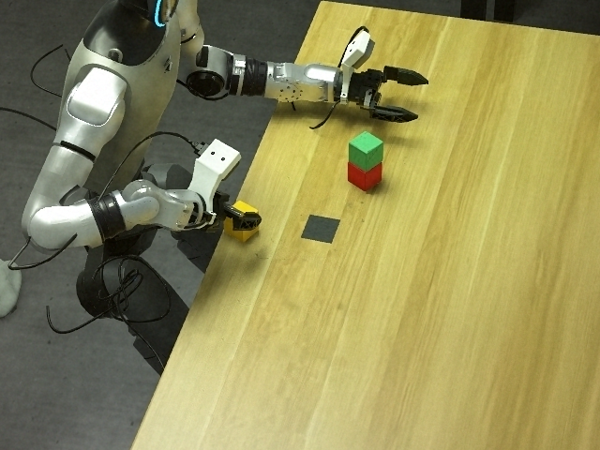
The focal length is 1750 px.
how far is it the red block seen at (353,175) to the green block seen at (359,150)
Report lengths in metres. 0.06
Need to know if the surface at (570,24) is further from the camera than the surface at (453,277). Return a boolean. true
Depth-wise, the surface at (595,202) or the surface at (483,12): which comes first? surface at (595,202)
Find the real distance, not the image one, between the surface at (453,277) and the surface at (567,109). Report lengths in metres. 0.46
The surface at (36,193) vs the surface at (567,109): is the first one nearer the camera? Return a boolean. true
How far does the camera sit from the green block seen at (359,150)? Report lengths in metres. 2.76
